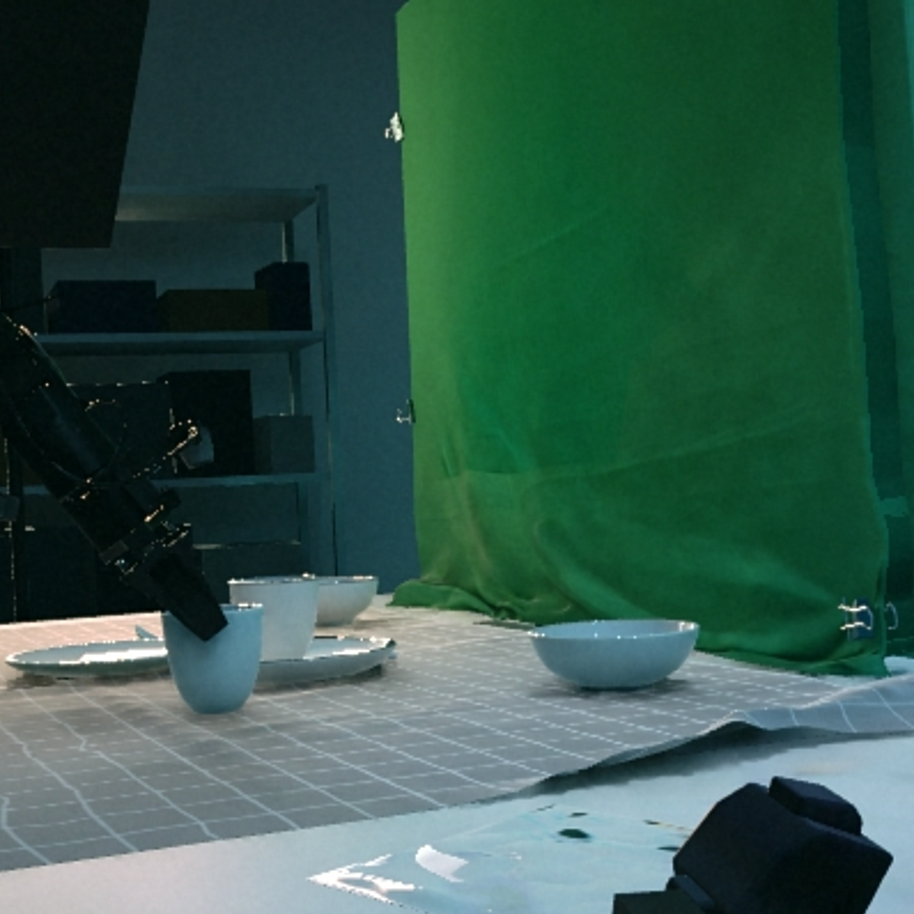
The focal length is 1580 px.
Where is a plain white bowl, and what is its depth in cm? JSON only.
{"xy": [644, 657], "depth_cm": 111.9}
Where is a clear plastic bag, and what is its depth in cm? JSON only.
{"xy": [561, 887], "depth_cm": 60.6}
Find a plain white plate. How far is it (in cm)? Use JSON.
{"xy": [138, 662], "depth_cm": 136.5}
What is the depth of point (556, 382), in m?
1.638
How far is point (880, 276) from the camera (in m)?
1.169
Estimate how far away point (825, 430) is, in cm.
120.3
